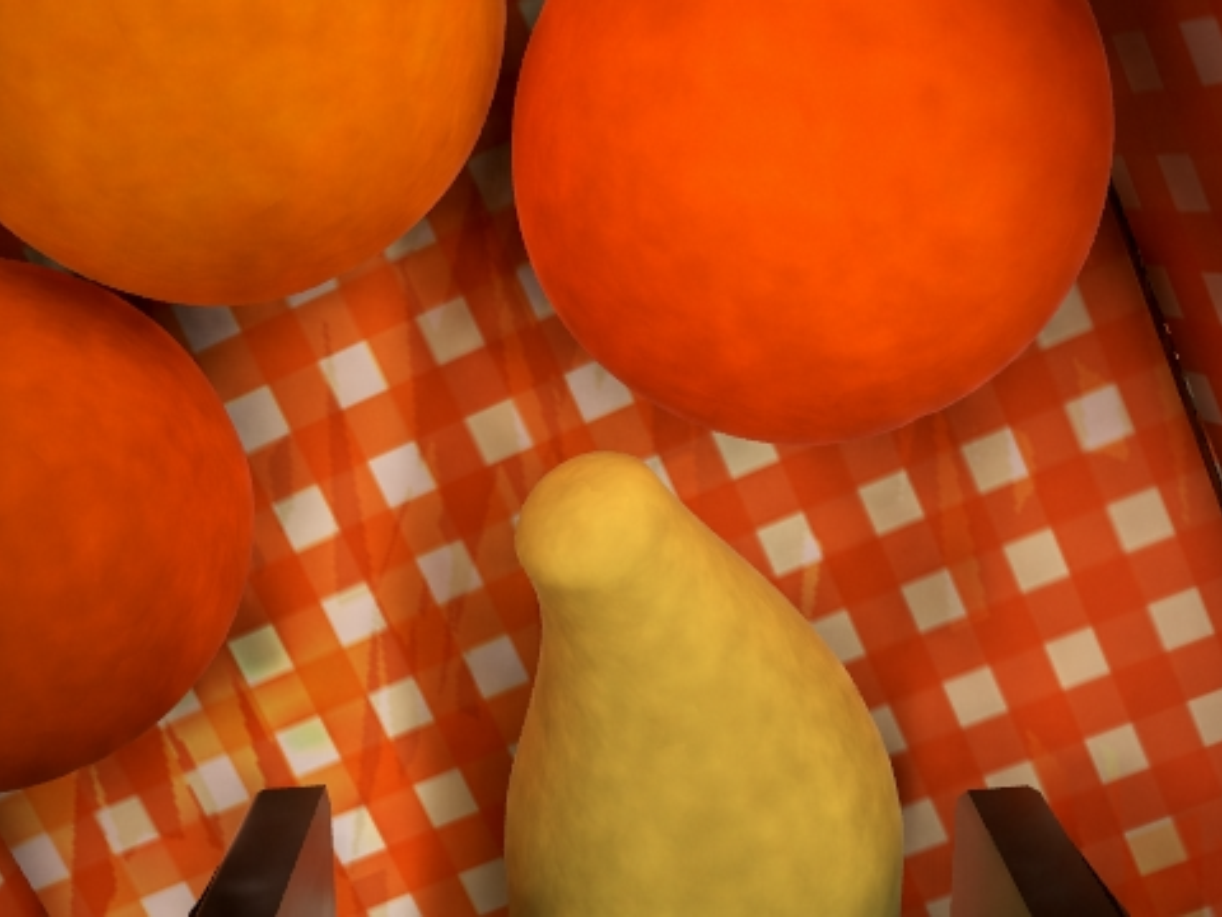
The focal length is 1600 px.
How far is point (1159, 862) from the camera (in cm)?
16.0
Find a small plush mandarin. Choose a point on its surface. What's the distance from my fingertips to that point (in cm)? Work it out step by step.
Where the fingertips would meet: at (644, 865), depth ≈ 14.8 cm
Small plush mandarin: at (36, 416), depth ≈ 11.9 cm
Forward = object depth - fingertip depth = 11.9 - 14.8 = -2.9 cm
Right of the fingertips ≈ -4.6 cm
Down from the fingertips ≈ -4.1 cm
Straight-line distance = sqrt(forward^2 + right^2 + down^2) = sqrt((-2.9)^2 + (-4.6)^2 + (-4.1)^2) = 6.8 cm
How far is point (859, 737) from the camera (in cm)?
12.9
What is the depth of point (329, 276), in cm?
12.6
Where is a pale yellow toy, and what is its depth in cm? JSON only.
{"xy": [647, 737], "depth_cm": 12.0}
